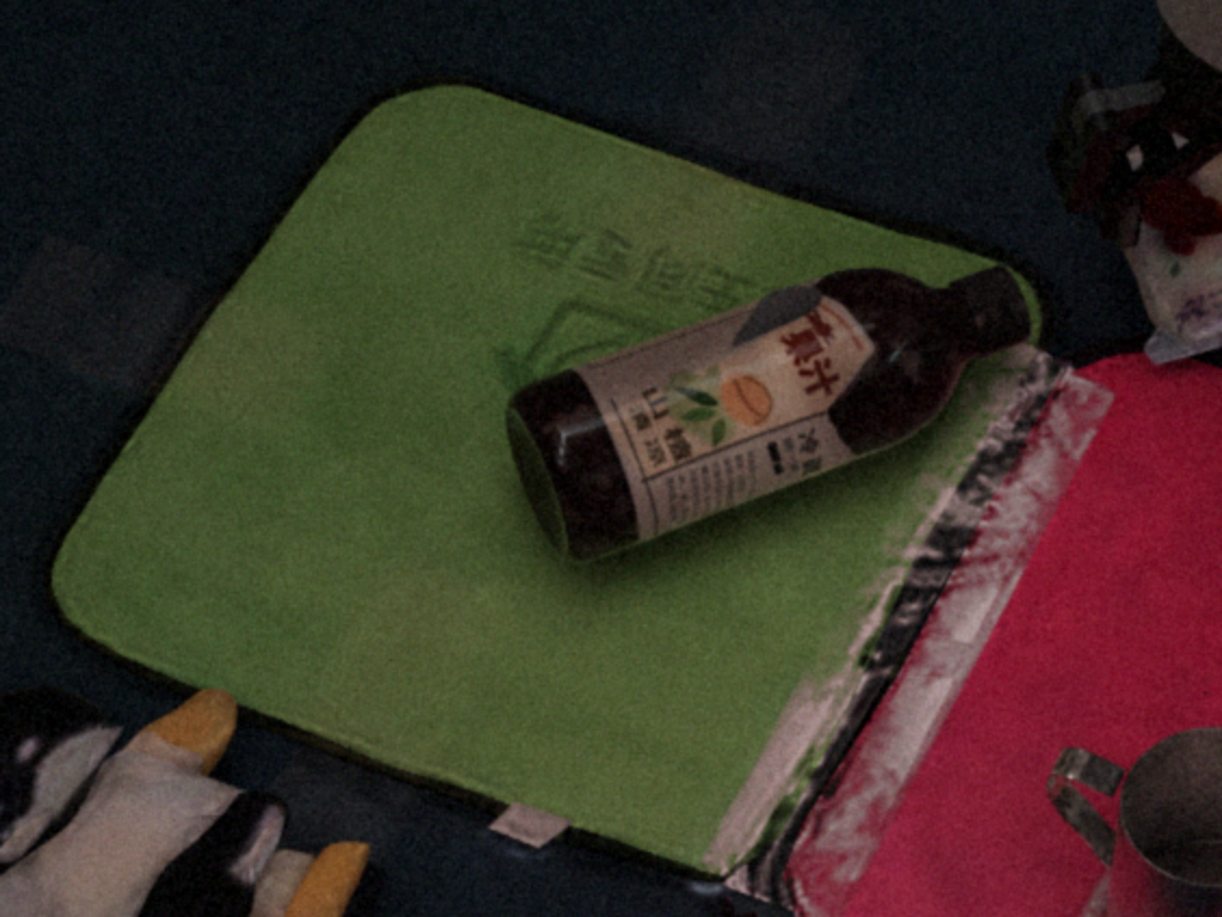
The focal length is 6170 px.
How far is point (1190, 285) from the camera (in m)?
2.29
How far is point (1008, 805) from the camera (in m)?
2.19
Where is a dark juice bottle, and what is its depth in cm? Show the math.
Pixel: (898, 367)
Edges: (522, 486), (972, 316)
Size in the image = √((972 − 522)² + (486 − 316)²) = 481 px
Real size ≈ 17.5 cm
Depth = focal length × real size / size in the image = 6170 × 17.5 / 481 = 224.5 cm
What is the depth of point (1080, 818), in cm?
213.1
